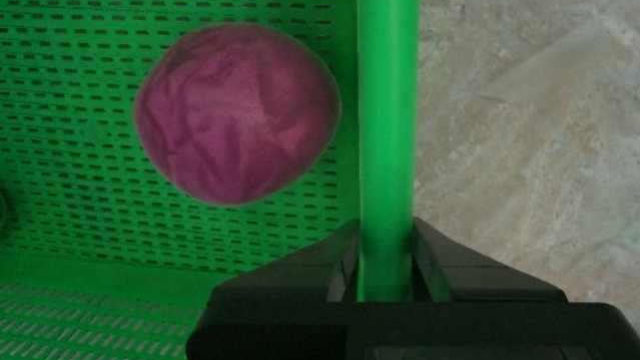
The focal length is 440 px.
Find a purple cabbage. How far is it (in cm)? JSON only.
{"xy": [226, 131], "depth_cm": 15.1}
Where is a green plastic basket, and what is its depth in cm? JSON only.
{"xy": [381, 101], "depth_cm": 11.1}
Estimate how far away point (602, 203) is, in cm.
21.7
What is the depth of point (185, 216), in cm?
25.7
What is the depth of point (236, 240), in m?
0.26
